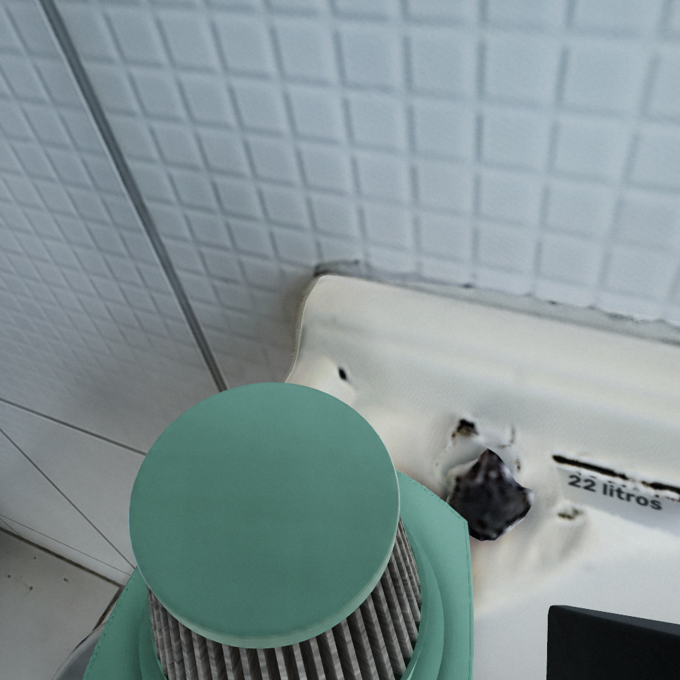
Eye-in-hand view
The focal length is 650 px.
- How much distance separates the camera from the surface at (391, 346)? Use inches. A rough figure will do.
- 10in
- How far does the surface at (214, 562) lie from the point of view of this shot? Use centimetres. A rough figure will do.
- 11cm
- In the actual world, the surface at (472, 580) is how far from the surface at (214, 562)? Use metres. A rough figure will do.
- 0.11m
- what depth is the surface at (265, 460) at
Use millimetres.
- 119mm
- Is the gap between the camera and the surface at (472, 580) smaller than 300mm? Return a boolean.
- true
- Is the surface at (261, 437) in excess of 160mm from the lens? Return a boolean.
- false
